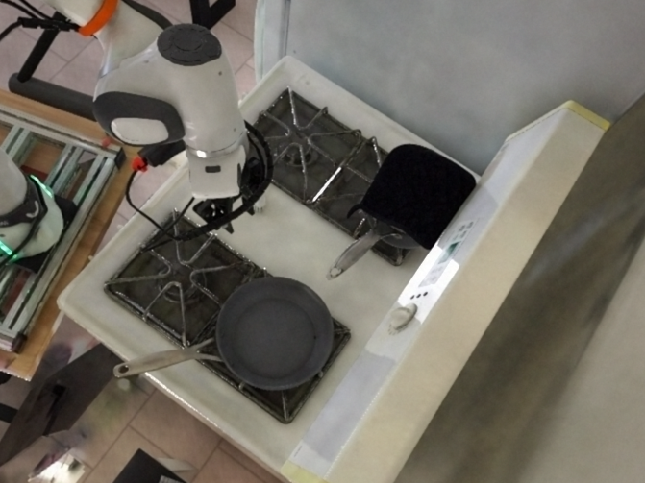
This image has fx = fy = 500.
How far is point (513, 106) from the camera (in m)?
0.942
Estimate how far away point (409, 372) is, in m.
0.672
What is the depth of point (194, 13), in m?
2.185
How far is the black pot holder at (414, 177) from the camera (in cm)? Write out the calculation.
Actual size ≈ 16.3 cm
Opposite edges: (376, 173), (449, 223)
Size in the image = sqrt((449 - 376)^2 + (223 - 173)^2) = 88 px
Depth = focal length * actual size / size in the image = 500 * 16.3 / 88 = 92.6 cm
